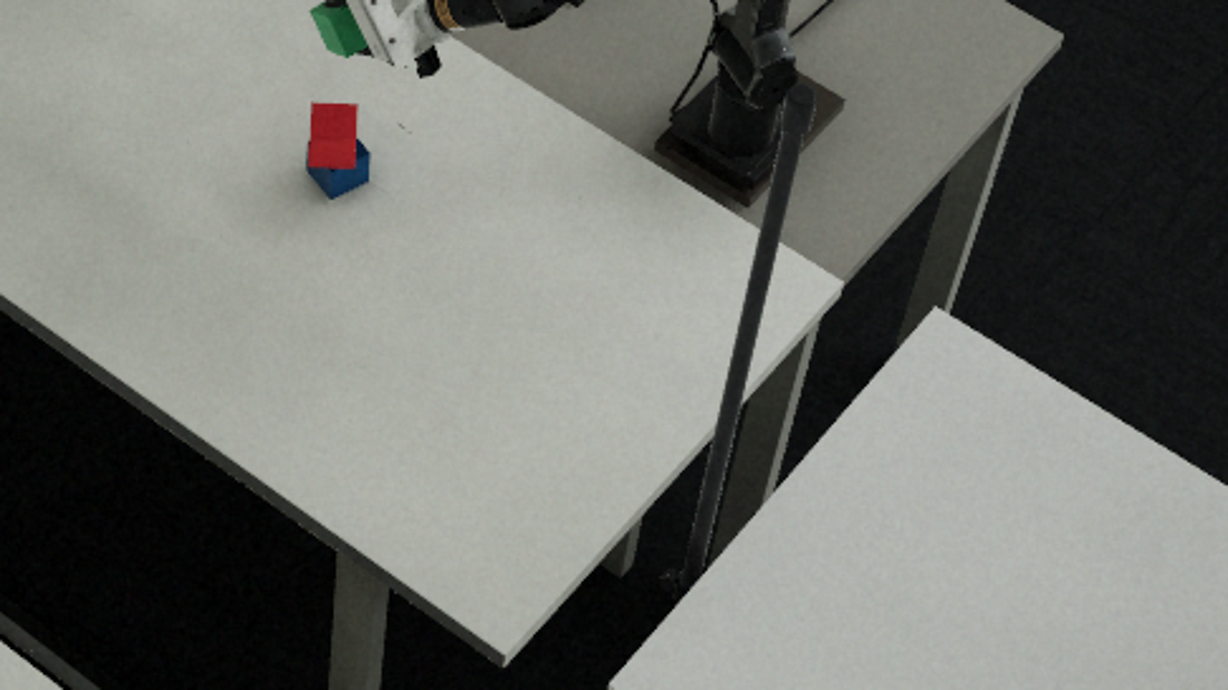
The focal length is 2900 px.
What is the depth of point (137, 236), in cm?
311.4
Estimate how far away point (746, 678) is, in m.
2.810
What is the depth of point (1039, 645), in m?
2.854
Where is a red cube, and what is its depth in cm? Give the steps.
Pixel: (337, 130)
Edge pixels: (331, 169), (334, 103)
Apparent span = √((334 - 331)² + (169 - 103)²) = 66 px
Real span ≈ 7.1 cm
Depth = focal length · real span / apparent span = 2900 · 7.1 / 66 = 312.0 cm
